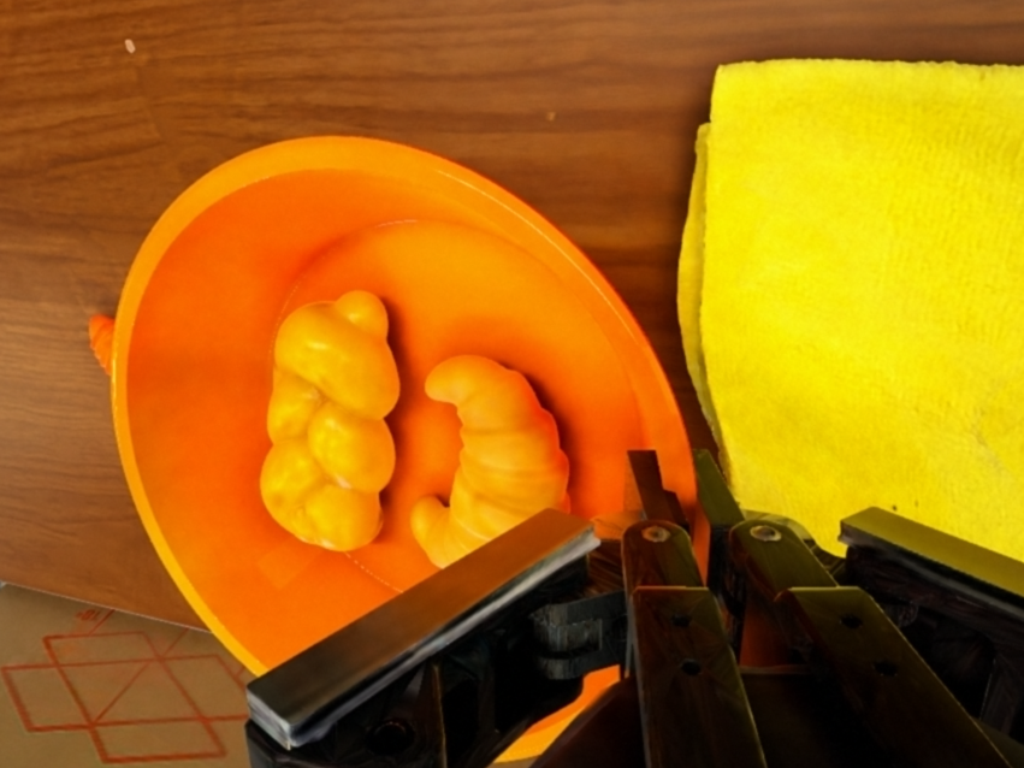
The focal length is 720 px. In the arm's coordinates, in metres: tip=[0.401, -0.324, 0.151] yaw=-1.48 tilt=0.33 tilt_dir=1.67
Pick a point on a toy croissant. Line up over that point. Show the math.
Toy croissant: at (510, 427)
Going straight down, the gripper lands at: (702, 392)
Gap right in the image ≈ -0.039 m
Gap up in the image ≈ 0.011 m (as if seen from straight overhead; perspective puts the point's pixel below the landing spot)
Image right, in the arm's axes = (cos(yaw), sin(yaw)) = (cos(-1.48), sin(-1.48)) = (0.091, -0.996)
Image up, in the arm's axes = (-sin(yaw), cos(yaw)) = (0.996, 0.091)
Move = gap right · image right + gap up · image up = -0.039 · (0.091, -0.996) + 0.011 · (0.996, 0.091) = (0.007, 0.040) m
Target = tip + move = (0.401, -0.324) + (0.007, 0.040) = (0.408, -0.284) m
Distance to move = √(0.007² + 0.040²) = 0.041 m
Lined up to begin with (within 0.02 m)? 0.041 ≥ 0.02, so no
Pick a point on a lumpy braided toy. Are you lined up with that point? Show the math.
Lumpy braided toy: at (336, 388)
Going straight down, the gripper lands at: (702, 392)
Gap right in the image ≈ -0.087 m
Gap up in the image ≈ 0.017 m
Image right, in the arm's axes = (cos(yaw), sin(yaw)) = (cos(-1.48), sin(-1.48)) = (0.091, -0.996)
Image up, in the arm's axes = (-sin(yaw), cos(yaw)) = (0.996, 0.091)
Move = gap right · image right + gap up · image up = -0.087 · (0.091, -0.996) + 0.017 · (0.996, 0.091) = (0.009, 0.088) m
Target = tip + move = (0.401, -0.324) + (0.009, 0.088) = (0.410, -0.236) m
Distance to move = √(0.009² + 0.088²) = 0.088 m
Lined up (within 0.02 m)? 0.088 ≥ 0.02, so no
